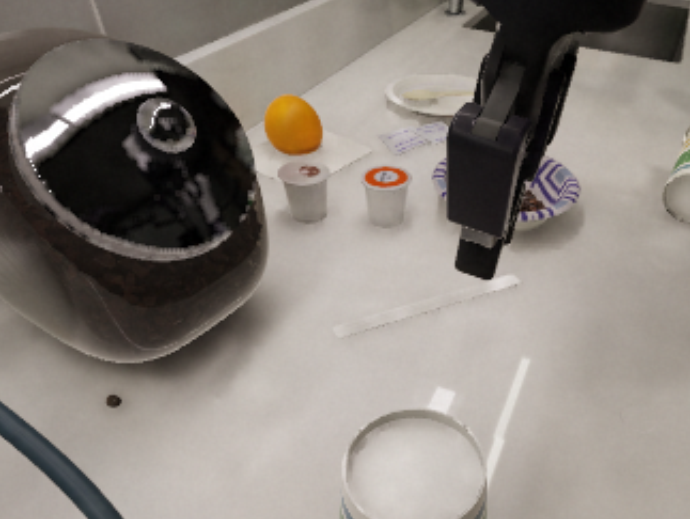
Q: How far into the scene is the white straw @ (417, 306), counting from the camera? Roughly is fine. Say it as you would aloud.
A: forty-six centimetres
Q: Depth-wise, the creamer cup @ (304, 206) or the point at (379, 142): which comes first?
A: the creamer cup @ (304, 206)
Q: How far off is the point at (137, 430) from whoever took this picture? Roughly is fine. Say it as you would aloud.
A: thirty-nine centimetres
Q: I'd like the distance from the camera to the point at (189, 515). Roughly is fine. Say it as you would aloud.
A: thirty-three centimetres
Q: Taking depth into account, what's the distance between the creamer cup @ (304, 206) and the white straw @ (417, 306)? Roughly is fine. Say it as you would aloud.
A: seventeen centimetres
Q: How far into the scene is the point at (509, 385), counting from the camera? Roughly is fine. Say it as you would aloud.
A: thirty-nine centimetres
